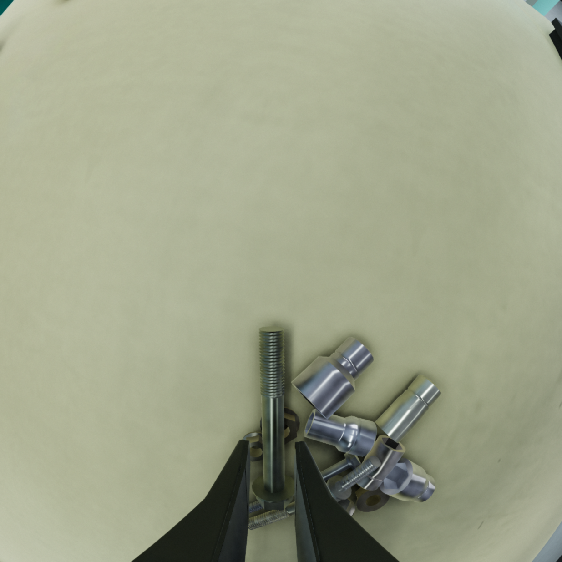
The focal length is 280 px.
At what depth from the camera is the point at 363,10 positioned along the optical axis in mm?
101

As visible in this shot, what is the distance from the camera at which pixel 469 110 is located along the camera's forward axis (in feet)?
0.330

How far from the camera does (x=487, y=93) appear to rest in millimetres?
102

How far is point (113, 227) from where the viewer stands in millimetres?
95

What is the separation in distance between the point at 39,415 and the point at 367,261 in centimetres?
17.1

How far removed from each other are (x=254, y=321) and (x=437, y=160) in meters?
0.101

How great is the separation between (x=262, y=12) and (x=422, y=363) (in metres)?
0.187

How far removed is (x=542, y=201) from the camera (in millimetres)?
101

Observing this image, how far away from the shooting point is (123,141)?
9.5 centimetres

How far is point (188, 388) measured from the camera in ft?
0.309

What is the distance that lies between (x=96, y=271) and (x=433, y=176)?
0.144 meters

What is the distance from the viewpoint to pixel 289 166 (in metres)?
0.097

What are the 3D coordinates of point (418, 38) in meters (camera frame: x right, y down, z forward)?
(0.079, -0.137, 0.101)

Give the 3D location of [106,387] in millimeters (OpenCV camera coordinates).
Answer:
(-71, 44, 93)
